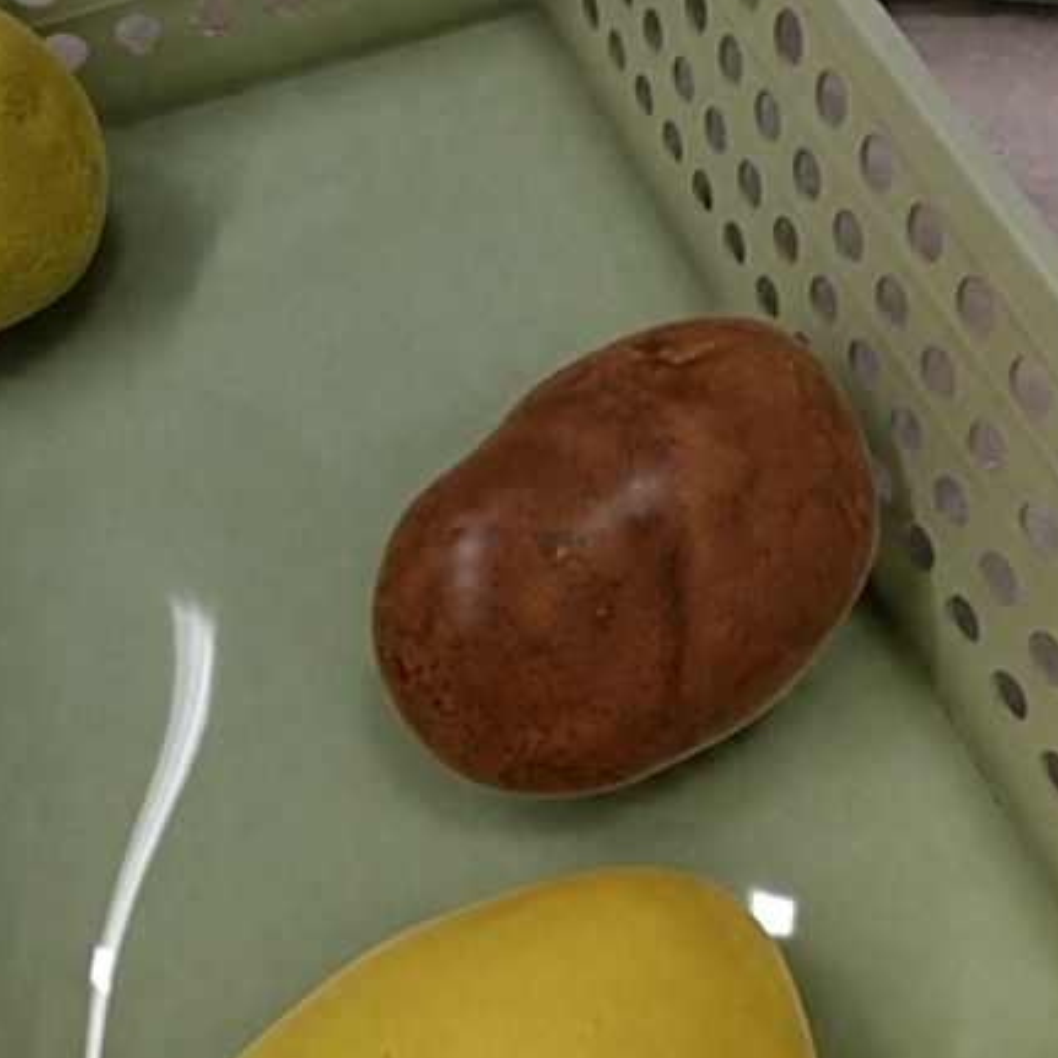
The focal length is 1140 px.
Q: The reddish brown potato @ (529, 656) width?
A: Roughly 8.2cm.
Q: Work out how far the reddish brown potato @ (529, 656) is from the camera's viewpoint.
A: Roughly 15.6cm.
